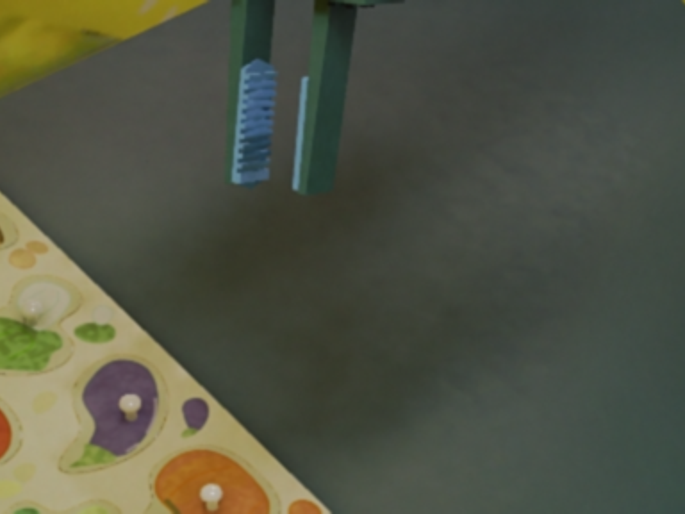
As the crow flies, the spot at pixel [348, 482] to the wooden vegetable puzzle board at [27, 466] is 0.15m.
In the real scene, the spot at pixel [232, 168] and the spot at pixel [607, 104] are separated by 0.41m, point to point.
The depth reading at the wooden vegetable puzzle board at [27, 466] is 1.56m.
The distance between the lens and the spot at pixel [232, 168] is 1.37m.
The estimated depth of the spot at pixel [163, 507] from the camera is 1.54m.
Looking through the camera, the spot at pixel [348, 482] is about 1.55m away.
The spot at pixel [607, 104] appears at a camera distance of 1.74m.
